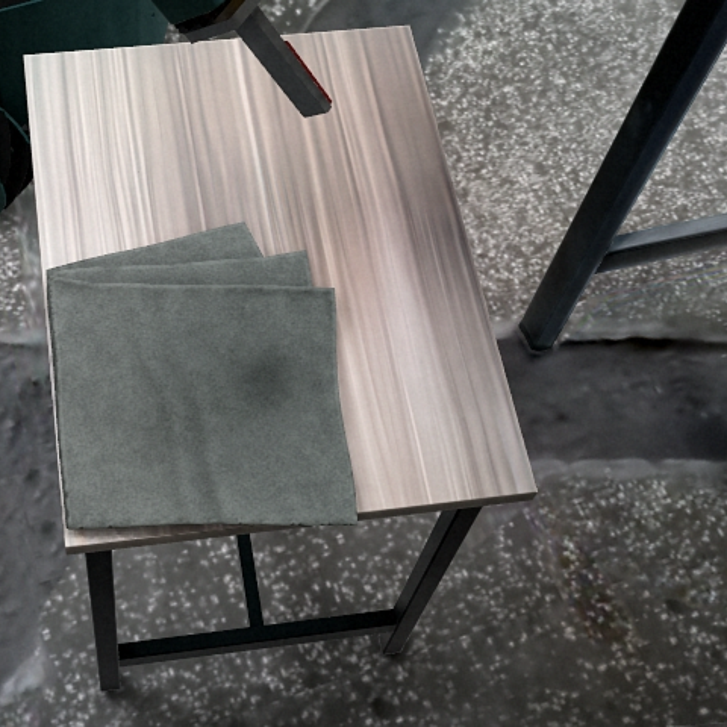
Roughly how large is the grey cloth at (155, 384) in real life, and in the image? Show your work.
Real size ≈ 19.0 cm
Edges: (54, 393), (337, 370)
Size in pixels = √((337 - 54)² + (393 - 370)²) = 284 px
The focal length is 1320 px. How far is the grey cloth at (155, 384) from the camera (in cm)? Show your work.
Distance from the camera = focal length · real size / size in pixels = 1320 · 19.0 / 284 = 88.3 cm
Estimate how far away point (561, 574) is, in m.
1.292
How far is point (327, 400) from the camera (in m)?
0.874
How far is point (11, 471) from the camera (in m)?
1.323
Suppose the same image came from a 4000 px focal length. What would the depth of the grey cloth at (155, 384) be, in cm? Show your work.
Distance from the camera = focal length · real size / size in pixels = 4000 · 19.0 / 284 = 267.6 cm
